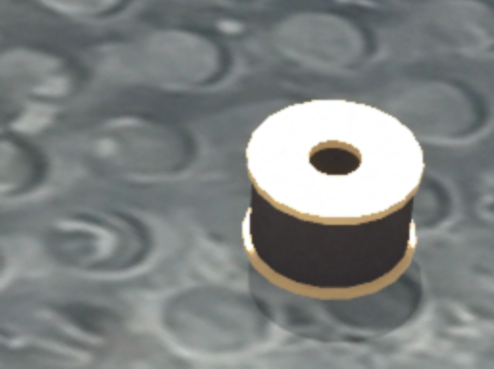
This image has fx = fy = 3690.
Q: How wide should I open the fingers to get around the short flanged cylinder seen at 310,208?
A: Approximately 0.024 meters.
